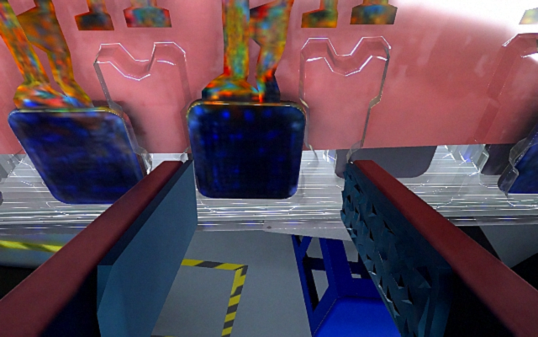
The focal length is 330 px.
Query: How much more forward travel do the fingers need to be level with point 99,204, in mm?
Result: Estimated 17mm.
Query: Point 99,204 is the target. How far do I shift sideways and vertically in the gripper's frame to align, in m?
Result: Move the gripper 0.059m to the left and 0.011m down.
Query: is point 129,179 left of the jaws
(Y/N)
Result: Y
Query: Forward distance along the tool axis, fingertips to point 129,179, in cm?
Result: Roughly 1.2cm ahead of the tips.
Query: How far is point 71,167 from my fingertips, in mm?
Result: About 64mm.
